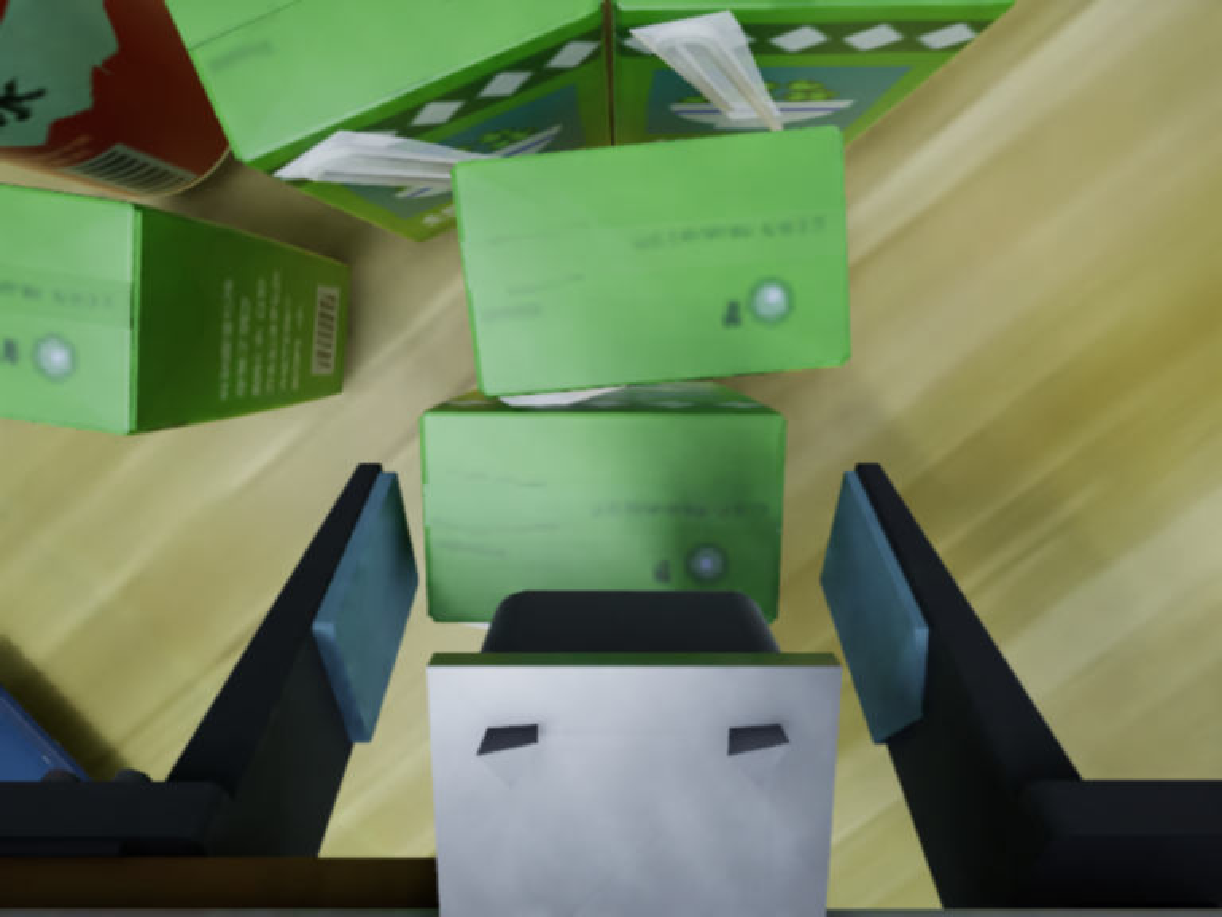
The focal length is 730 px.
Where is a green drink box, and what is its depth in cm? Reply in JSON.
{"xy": [129, 279], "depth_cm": 12.1}
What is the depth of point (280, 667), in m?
0.097
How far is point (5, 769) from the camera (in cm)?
24.6
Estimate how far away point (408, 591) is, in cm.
14.2
